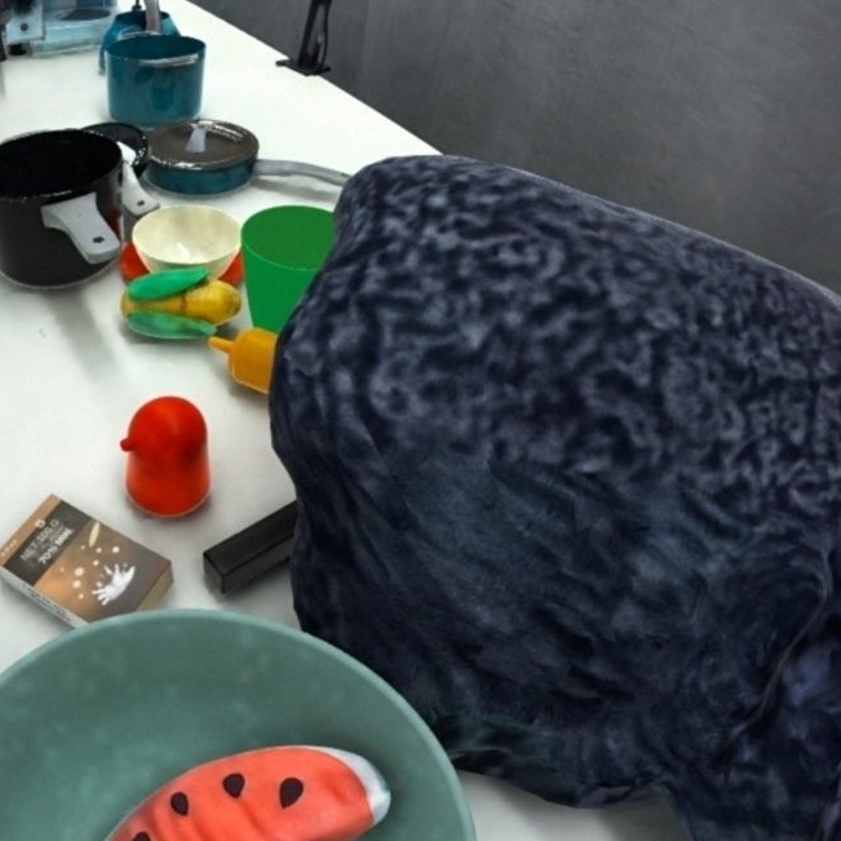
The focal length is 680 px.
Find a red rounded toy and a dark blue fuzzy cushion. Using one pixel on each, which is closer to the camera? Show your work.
Red rounded toy: pixel (169, 487), depth ≈ 32.2 cm
Dark blue fuzzy cushion: pixel (526, 509), depth ≈ 21.5 cm
Comparison: 21.5 < 32.2
Closer: dark blue fuzzy cushion
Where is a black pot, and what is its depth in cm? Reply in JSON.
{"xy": [78, 209], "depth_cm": 41.2}
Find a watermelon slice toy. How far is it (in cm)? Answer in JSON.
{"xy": [225, 826], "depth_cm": 18.3}
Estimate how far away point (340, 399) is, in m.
0.217
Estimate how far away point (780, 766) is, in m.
0.203
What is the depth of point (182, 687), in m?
0.224
